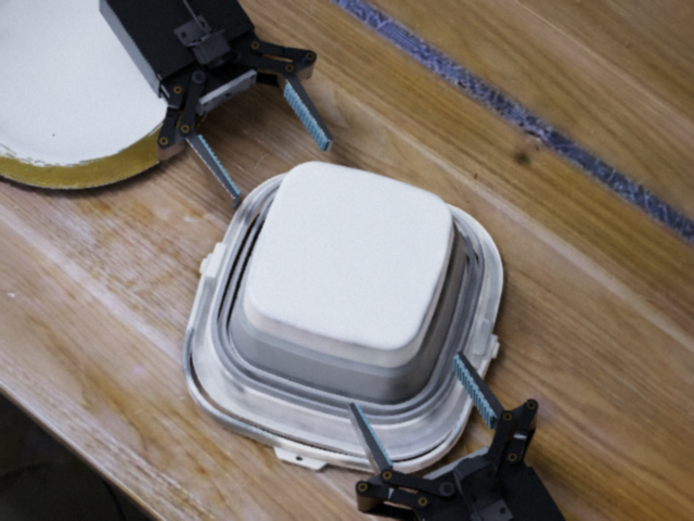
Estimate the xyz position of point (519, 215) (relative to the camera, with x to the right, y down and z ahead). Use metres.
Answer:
(0.148, -0.039, 1.572)

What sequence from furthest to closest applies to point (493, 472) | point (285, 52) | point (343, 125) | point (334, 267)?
point (343, 125) → point (285, 52) → point (334, 267) → point (493, 472)

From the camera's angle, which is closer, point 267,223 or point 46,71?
point 267,223

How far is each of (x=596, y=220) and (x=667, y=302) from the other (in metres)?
0.09

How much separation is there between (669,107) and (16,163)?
1.871 ft

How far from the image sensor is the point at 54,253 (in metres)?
1.55

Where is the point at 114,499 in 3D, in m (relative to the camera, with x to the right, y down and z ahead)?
(-0.250, 0.257, 1.979)

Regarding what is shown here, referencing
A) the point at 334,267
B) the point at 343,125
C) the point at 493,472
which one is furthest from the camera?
the point at 343,125

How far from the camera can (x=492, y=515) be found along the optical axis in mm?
1329

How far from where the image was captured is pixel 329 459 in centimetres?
146.4

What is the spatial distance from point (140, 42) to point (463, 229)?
304 millimetres

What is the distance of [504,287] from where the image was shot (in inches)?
60.82

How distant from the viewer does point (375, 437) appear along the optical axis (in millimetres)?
1378

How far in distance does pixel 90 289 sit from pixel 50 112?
0.567ft

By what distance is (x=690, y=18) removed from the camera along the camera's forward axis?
5.431 feet

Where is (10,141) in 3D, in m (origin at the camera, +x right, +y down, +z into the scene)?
(-0.290, -0.102, 1.585)

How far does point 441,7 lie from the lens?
1.66 meters

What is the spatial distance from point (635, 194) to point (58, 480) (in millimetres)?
1061

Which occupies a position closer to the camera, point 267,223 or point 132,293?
point 267,223

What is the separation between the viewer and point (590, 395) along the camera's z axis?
59.29 inches

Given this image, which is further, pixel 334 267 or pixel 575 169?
pixel 575 169

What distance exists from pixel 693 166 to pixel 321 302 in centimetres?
39.0

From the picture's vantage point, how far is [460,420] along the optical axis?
147.1 centimetres
